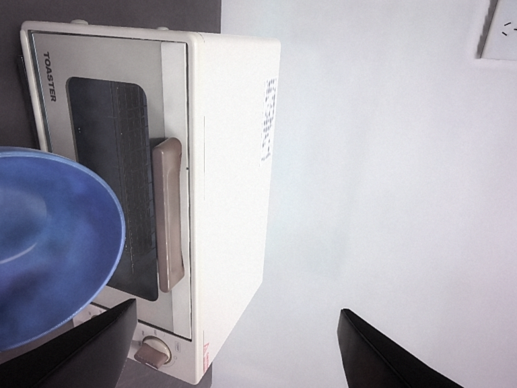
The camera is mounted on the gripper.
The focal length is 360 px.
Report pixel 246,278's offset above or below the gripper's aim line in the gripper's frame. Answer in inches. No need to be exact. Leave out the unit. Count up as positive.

-6

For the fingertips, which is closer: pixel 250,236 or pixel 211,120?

pixel 211,120

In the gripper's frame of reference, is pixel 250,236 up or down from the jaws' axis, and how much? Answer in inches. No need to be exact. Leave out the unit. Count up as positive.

-4

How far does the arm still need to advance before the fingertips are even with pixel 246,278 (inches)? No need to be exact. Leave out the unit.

13

